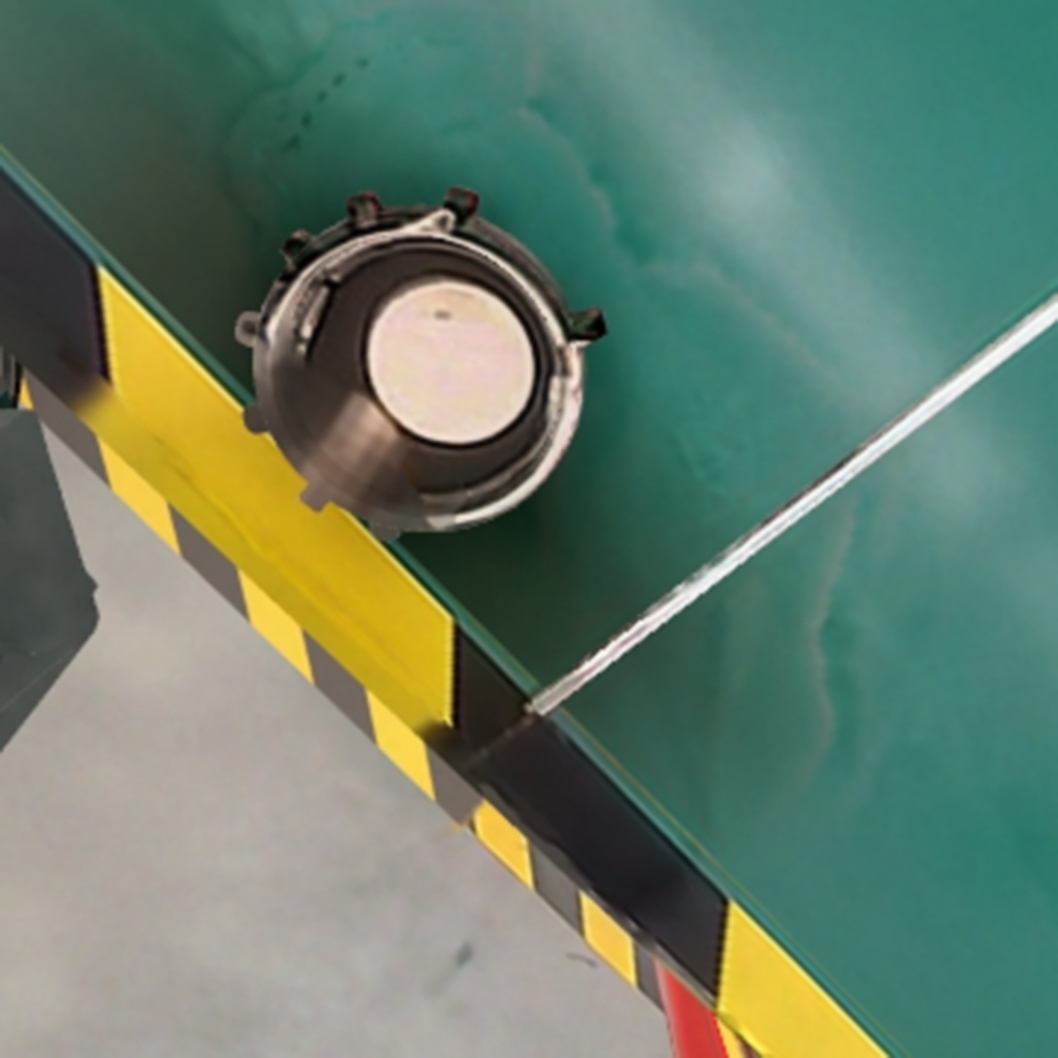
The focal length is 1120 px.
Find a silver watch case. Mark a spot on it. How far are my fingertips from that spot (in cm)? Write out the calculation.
Where the fingertips would meet: pixel (634, 501), depth ≈ 6.9 cm
Silver watch case: pixel (474, 374), depth ≈ 17.0 cm
Ahead = object depth - fingertip depth = 17.0 - 6.9 = 10.1 cm
Right of the fingertips ≈ -2.7 cm
Down from the fingertips ≈ -2.2 cm
Straight-line distance = sqrt(ahead^2 + right^2 + down^2) = sqrt(10.1^2 + (-2.7)^2 + (-2.2)^2) = 10.7 cm
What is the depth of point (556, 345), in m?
0.162
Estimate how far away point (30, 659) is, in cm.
6.2
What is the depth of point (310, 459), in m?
0.168
